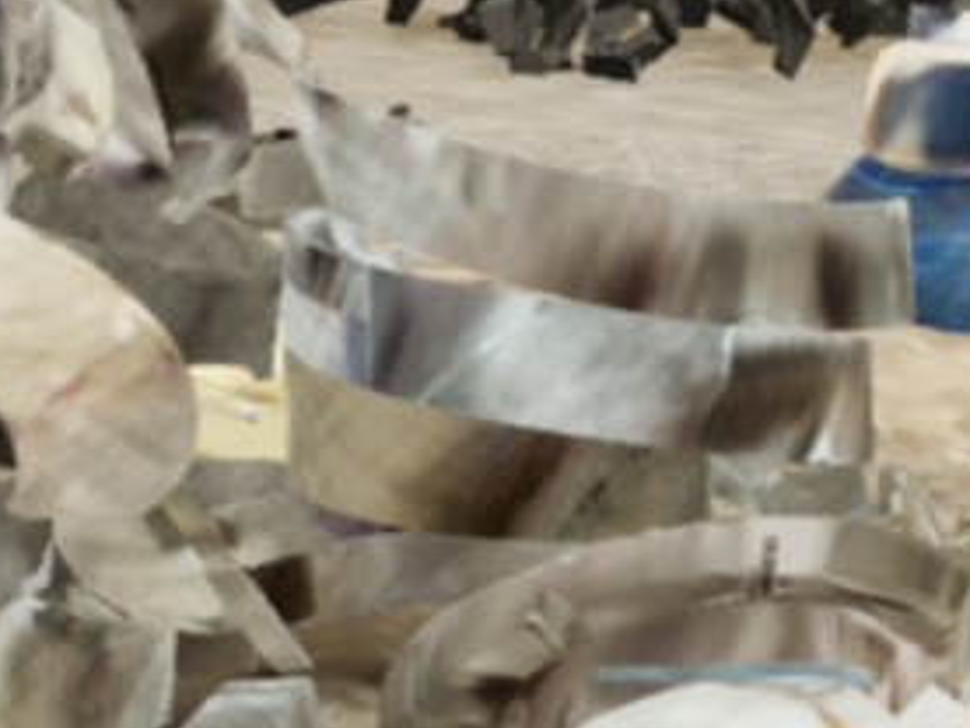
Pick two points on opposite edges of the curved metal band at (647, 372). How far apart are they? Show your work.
Physical span ≈ 12.8 cm
Edges: (283, 286), (871, 425)
Span in the image = √((871 − 283)² + (425 − 286)²) = 604 px
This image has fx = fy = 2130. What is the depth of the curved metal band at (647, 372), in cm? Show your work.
Distance from the camera = focal length × physical span ÷ span in the image = 2130 × 12.8 ÷ 604 = 45.1 cm
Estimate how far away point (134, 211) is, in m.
0.51
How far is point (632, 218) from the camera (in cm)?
41.7
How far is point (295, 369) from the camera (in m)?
0.47
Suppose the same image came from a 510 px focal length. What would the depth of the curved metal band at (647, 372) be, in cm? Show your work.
Distance from the camera = focal length × physical span ÷ span in the image = 510 × 12.8 ÷ 604 = 10.8 cm
